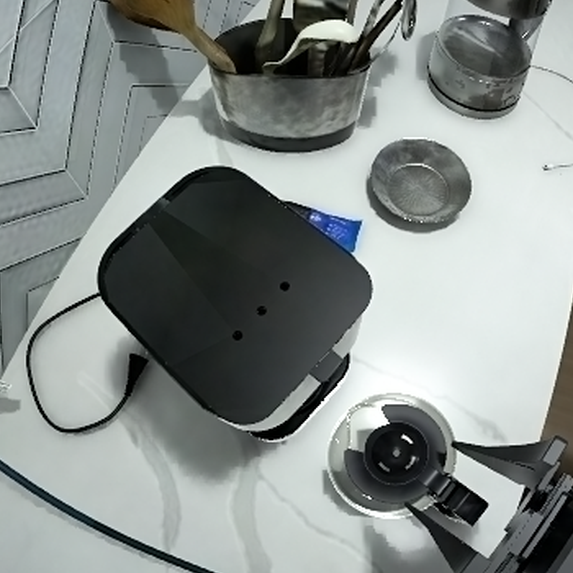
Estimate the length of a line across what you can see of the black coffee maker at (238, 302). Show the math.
Physical size ≈ 13.7 cm
Opposite edges: (168, 373), (315, 226)
Size in pixels = √((315 - 168)² + (373 - 226)²) = 208 px
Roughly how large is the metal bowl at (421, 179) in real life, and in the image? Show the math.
Physical size ≈ 13.3 cm
Opposite edges: (372, 180), (471, 180)
Size in pixels = 471 - 372 = 99 px
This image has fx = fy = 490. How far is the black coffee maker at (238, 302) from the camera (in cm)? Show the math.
Depth = focal length × physical size / size in pixels = 490 × 13.7 / 208 = 32.3 cm
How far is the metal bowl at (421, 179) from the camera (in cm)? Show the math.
Depth = focal length × physical size / size in pixels = 490 × 13.3 / 99 = 65.8 cm
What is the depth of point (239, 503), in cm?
46.1
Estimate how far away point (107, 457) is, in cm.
48.5
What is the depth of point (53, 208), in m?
0.547
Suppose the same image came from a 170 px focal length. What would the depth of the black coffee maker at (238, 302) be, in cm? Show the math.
Depth = focal length × physical size / size in pixels = 170 × 13.7 / 208 = 11.2 cm
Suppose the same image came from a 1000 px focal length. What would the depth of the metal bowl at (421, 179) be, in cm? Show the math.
Depth = focal length × physical size / size in pixels = 1000 × 13.3 / 99 = 134.3 cm
